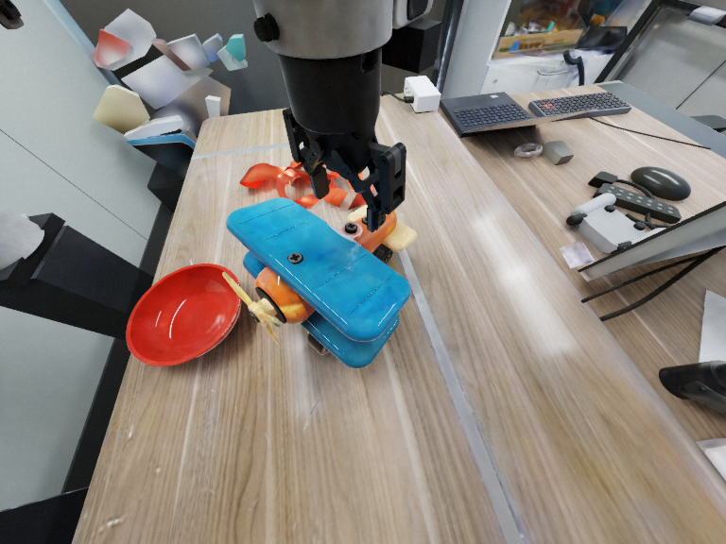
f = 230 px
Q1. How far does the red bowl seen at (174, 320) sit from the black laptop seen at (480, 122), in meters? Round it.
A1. ~0.92 m

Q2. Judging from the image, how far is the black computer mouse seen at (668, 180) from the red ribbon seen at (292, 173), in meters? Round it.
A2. ~0.88 m

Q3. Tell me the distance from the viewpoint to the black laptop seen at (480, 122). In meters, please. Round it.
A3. ~0.70 m

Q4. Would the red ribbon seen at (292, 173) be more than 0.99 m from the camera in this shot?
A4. no

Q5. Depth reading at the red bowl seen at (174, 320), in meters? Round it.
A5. ~0.38 m

